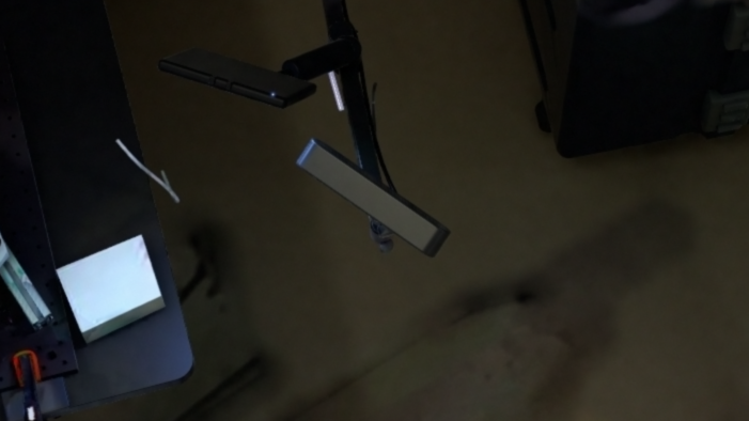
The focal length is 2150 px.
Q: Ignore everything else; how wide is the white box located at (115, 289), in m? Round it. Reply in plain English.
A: Around 0.1 m, I'd say.
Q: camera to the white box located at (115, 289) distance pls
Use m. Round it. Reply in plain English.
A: I'd say 2.5 m.
